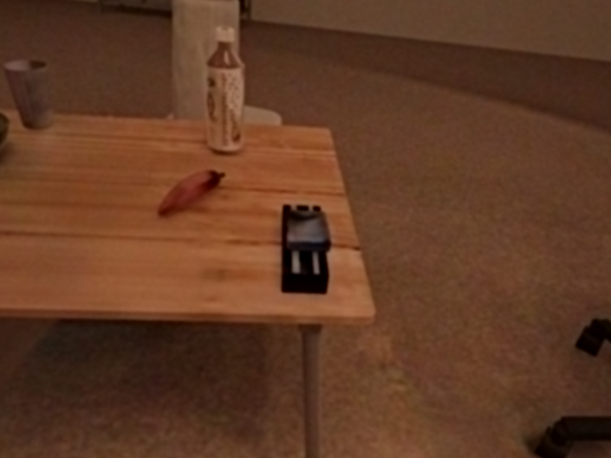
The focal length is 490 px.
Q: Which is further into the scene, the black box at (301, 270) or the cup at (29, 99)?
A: cup
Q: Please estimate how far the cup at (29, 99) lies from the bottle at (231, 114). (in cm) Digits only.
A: 37.5
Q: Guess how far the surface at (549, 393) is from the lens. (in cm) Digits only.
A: 108.0
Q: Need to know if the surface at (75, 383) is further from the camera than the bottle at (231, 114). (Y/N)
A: Y
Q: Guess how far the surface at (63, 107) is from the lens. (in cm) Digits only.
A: 229.6
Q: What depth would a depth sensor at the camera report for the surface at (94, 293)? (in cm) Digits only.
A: 56.7
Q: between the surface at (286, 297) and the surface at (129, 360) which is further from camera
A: surface at (129, 360)
